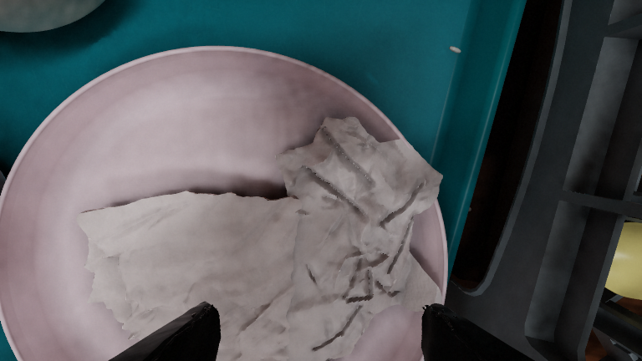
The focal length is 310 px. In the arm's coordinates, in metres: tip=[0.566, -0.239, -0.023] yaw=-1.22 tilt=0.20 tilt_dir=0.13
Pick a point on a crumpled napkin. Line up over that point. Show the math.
Crumpled napkin: at (359, 251)
Going straight down, the gripper lands at: (315, 254)
Error right in the picture ≈ 0.019 m
Error up in the picture ≈ 0.003 m
Picture right, in the arm's axes = (cos(yaw), sin(yaw)) = (cos(-1.22), sin(-1.22)) = (0.344, -0.939)
Picture up, in the arm's axes = (-sin(yaw), cos(yaw)) = (0.939, 0.344)
Move = error right × picture right + error up × picture up = 0.019 × (0.344, -0.939) + 0.003 × (0.939, 0.344) = (0.009, -0.017) m
Target = tip + move = (0.566, -0.239) + (0.009, -0.017) = (0.575, -0.256) m
Length of the move = √(0.009² + (-0.017)²) = 0.019 m
Lined up before moving (within 0.02 m)? 0.019 < 0.02, so yes
